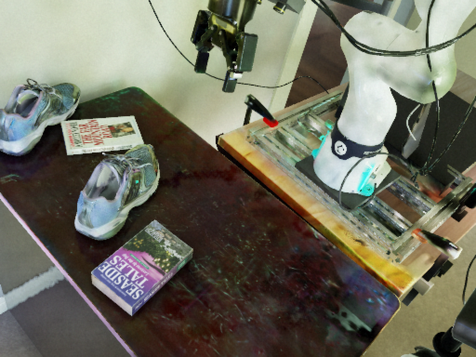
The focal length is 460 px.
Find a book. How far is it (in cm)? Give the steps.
Position in the image: (153, 259)
Edges: (108, 296), (173, 234)
Apparent span = sqrt((173 - 108)^2 + (296 - 234)^2) = 90 px
Actual span ≈ 17.2 cm
Distance from the camera = focal length * actual span / apparent span = 460 * 17.2 / 90 = 87.9 cm
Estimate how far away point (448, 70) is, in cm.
84.9
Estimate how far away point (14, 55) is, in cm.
105.4
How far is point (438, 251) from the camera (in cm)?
109.4
